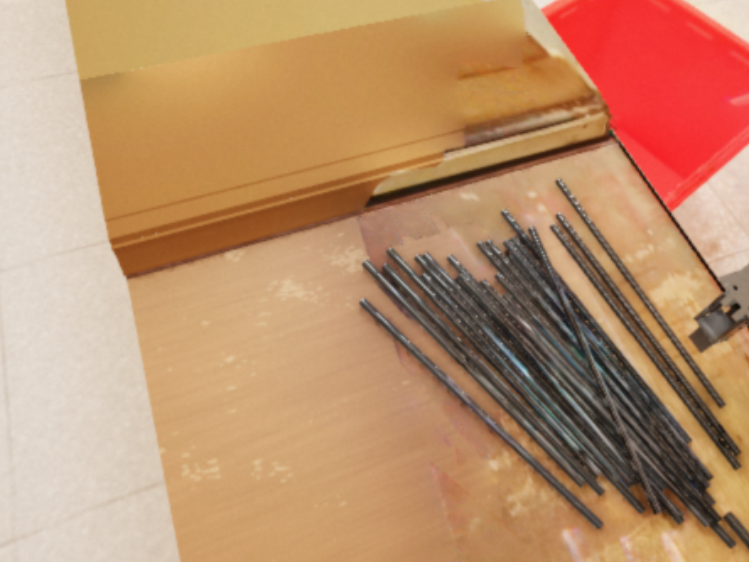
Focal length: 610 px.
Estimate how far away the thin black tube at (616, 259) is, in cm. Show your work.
Physical span: about 35.4 cm
Edges: (557, 178), (723, 406)
Span in the image = sqrt((723 - 557)^2 + (406 - 178)^2) = 282 px
Depth = focal length * physical span / span in the image = 610 * 35.4 / 282 = 76.6 cm
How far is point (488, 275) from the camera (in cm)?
76.8
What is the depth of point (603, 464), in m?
0.651
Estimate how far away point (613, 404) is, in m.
0.671
